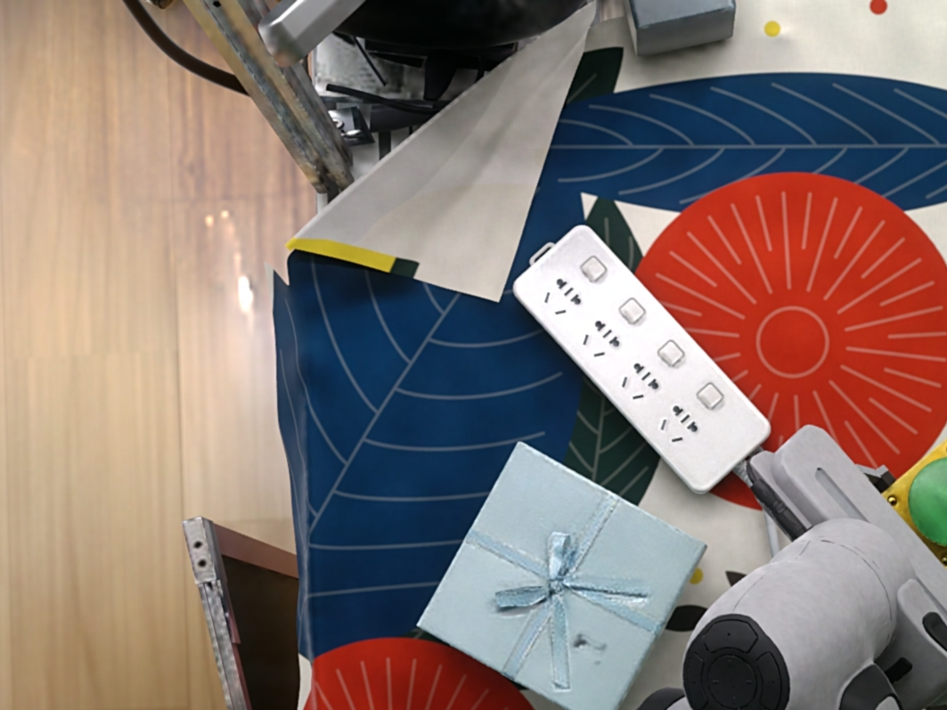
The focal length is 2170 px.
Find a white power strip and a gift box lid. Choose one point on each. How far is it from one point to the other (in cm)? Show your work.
White power strip: at (618, 346), depth ~ 156.7 cm
Gift box lid: at (579, 580), depth ~ 150.7 cm
Gap across the image ~ 16.7 cm
Depth gap = 156.7 - 150.7 = 6.0 cm
Distance = sqrt(gap across the image**2 + depth gap**2) = sqrt(16.7**2 + 6.0**2) = 17.7 cm
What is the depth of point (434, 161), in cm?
158.6
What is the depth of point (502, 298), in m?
1.606
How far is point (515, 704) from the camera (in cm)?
157.7
